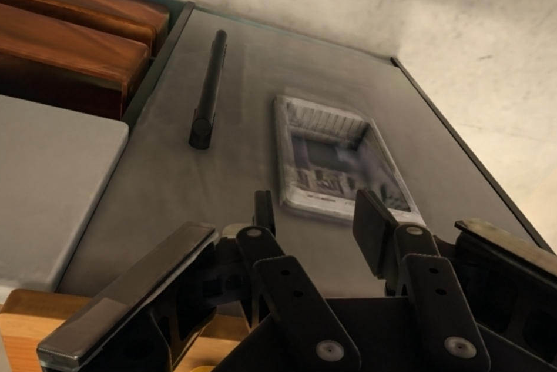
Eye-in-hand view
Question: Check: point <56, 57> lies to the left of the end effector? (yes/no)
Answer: Yes

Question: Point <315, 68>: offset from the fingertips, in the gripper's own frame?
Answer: Right by 6.0 centimeters, up by 2.3 centimeters, forward by 37.2 centimeters

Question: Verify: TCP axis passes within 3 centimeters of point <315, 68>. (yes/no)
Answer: No

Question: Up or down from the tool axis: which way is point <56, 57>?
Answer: Up

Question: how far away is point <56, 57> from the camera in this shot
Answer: ~34.0 centimeters

